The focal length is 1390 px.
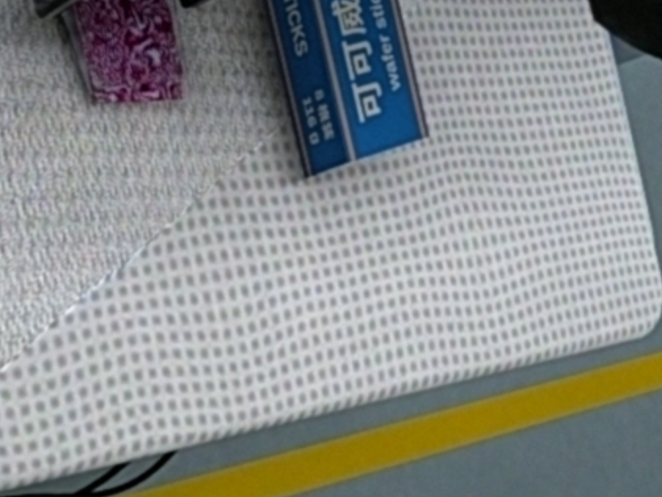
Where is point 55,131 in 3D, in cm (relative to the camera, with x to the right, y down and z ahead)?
(-13.4, -5.7, 66.4)

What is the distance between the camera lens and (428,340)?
785 mm

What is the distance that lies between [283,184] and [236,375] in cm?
10.8

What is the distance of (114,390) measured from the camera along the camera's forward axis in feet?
2.166

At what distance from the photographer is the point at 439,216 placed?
807 mm

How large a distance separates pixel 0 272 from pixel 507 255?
1.067 feet

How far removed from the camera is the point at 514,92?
863 millimetres

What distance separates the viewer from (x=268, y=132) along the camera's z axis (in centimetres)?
74.3

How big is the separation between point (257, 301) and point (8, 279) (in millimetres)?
140

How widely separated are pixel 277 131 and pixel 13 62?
0.156m

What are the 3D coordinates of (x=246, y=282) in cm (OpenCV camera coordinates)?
(-4.4, 1.7, 71.7)

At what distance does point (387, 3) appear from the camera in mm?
757

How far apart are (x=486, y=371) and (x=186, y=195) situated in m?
0.218

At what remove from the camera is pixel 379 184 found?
2.571 feet

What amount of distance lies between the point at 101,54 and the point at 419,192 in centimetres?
21.5

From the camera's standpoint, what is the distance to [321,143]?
734 mm

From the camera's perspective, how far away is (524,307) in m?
0.835

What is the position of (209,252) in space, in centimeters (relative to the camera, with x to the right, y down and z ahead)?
(-6.2, 0.2, 70.7)
